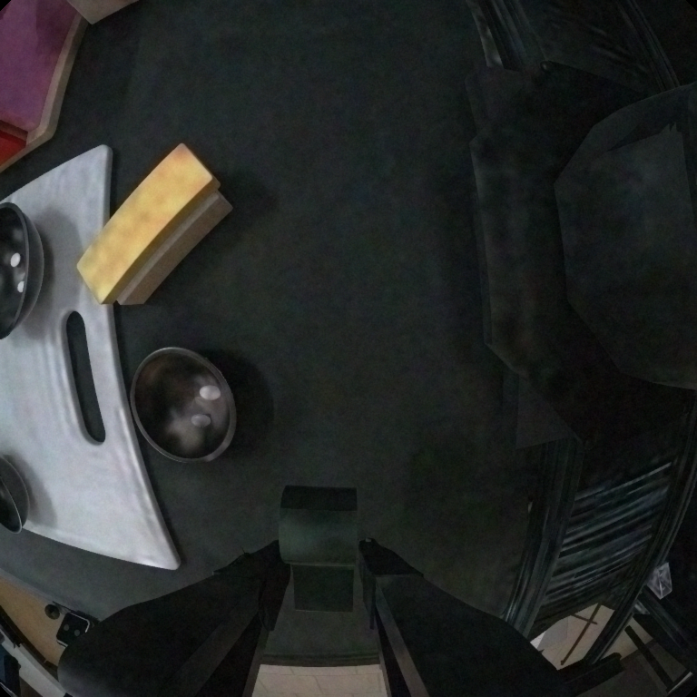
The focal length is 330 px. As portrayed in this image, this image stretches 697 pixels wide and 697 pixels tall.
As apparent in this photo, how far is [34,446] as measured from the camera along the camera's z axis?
15.7 centimetres

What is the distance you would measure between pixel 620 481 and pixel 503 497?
109 mm

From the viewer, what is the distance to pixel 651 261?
0.071m

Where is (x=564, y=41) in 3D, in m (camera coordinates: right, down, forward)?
(0.154, -0.219, 0.128)

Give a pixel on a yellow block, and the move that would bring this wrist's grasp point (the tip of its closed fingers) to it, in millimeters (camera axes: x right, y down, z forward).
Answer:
[176,208], offset (-62, -123, 19)

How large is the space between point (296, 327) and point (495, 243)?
96mm

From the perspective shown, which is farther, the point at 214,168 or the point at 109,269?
the point at 214,168

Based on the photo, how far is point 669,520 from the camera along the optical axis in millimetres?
170

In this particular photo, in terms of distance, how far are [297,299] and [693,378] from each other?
6.81 inches

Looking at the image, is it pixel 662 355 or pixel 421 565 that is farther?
pixel 421 565

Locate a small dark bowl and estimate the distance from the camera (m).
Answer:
(179, 401), 0.159 m

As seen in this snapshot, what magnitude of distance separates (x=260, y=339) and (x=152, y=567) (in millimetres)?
197

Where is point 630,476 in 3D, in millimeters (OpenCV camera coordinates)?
(213, 97, 175)

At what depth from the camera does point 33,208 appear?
13.4 centimetres

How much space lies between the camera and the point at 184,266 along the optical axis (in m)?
0.151

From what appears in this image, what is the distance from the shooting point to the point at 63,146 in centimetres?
13.6

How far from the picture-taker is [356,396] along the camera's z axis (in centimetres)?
16.1

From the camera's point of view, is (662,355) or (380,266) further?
(380,266)

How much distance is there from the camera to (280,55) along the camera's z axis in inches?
5.24
